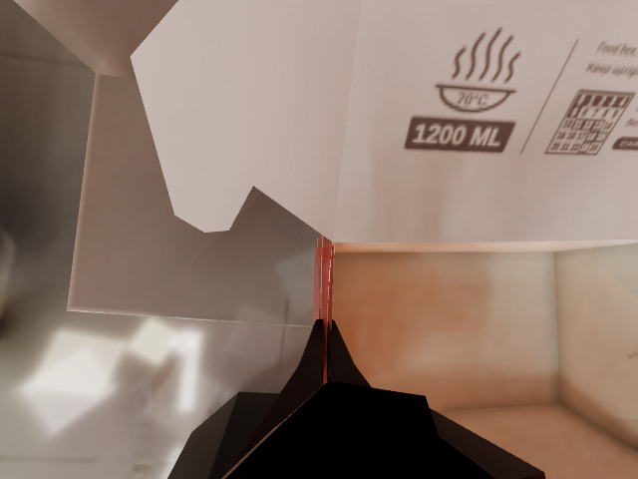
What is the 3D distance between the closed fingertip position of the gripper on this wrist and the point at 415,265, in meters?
0.09

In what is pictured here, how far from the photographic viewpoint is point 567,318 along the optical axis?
7.74 inches

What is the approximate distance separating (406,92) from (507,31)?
29mm

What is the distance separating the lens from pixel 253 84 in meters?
0.08

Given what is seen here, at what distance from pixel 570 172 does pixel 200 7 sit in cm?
13.2

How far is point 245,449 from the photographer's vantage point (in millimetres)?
65

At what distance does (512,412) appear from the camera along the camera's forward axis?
191 millimetres

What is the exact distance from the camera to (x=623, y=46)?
8.5 centimetres

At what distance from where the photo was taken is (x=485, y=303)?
0.650ft

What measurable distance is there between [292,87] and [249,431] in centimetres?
38.2

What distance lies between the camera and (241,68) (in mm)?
76

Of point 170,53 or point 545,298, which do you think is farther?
point 545,298

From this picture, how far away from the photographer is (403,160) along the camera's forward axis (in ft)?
0.32

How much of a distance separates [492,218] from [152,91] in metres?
0.12

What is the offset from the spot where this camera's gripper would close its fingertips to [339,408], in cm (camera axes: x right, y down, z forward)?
(-0.1, -3.0, -11.5)

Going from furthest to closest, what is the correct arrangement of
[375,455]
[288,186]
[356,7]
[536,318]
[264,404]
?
[264,404] > [536,318] > [288,186] > [356,7] > [375,455]

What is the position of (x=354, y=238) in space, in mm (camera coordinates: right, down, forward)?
(14, -1, 115)

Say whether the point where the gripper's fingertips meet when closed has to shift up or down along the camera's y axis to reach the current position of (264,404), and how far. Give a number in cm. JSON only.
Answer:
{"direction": "down", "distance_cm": 18.9}

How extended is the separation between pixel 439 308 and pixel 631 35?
0.501 feet

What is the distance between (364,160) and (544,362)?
209 millimetres

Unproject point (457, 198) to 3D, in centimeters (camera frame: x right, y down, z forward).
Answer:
(5.2, -1.6, 11.0)

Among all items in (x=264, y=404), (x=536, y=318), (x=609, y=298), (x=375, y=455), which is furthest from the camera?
(x=264, y=404)

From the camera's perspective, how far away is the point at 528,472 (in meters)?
0.01

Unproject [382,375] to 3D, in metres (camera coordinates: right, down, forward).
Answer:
(0.041, 0.089, 0.189)

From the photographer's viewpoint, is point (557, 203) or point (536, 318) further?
point (536, 318)

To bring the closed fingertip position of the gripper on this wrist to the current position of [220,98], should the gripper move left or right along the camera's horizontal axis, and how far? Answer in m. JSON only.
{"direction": "left", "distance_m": 0.030}
